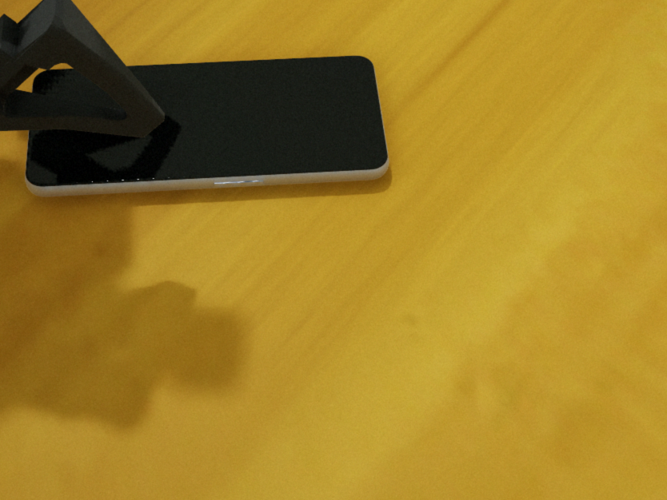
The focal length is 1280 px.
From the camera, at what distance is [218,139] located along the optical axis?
578 mm

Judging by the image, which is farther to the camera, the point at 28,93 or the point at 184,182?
the point at 184,182

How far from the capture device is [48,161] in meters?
0.57

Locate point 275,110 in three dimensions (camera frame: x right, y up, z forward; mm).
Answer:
(-27, 64, 590)

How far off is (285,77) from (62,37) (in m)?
0.17

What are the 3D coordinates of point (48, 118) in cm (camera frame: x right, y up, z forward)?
(-10.9, 5.0, 48.8)

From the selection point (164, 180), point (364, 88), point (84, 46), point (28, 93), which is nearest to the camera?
point (84, 46)

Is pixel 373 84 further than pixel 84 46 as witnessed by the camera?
Yes

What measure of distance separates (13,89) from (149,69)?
137 millimetres

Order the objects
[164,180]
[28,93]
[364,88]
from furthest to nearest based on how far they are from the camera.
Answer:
1. [364,88]
2. [164,180]
3. [28,93]

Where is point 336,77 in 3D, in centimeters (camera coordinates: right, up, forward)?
(0.1, 8.2, 60.5)

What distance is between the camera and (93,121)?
49.8cm

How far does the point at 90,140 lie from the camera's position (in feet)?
1.89

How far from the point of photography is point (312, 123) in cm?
58.5

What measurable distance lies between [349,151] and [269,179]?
0.04 metres

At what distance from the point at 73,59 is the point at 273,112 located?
14.7 cm

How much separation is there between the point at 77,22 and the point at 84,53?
0.01 metres

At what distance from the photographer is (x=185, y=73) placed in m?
0.60

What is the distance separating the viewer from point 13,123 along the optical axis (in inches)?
19.00

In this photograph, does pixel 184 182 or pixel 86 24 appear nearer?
pixel 86 24

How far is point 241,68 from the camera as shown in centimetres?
60.7

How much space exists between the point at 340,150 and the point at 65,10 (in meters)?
0.17

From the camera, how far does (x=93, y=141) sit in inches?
22.64
